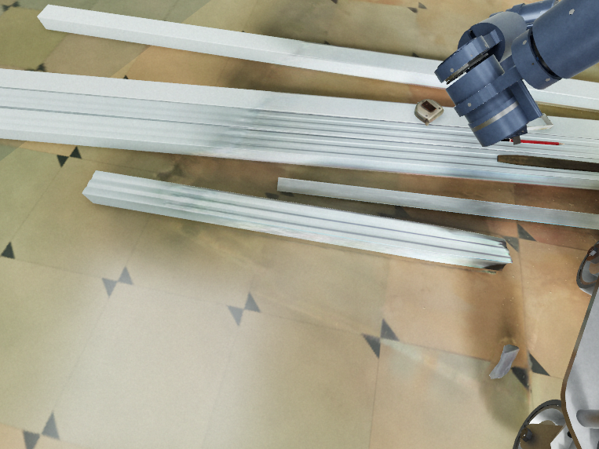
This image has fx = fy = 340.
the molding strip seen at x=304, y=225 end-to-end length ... 1.03 metres
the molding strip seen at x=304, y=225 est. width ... 0.08 metres
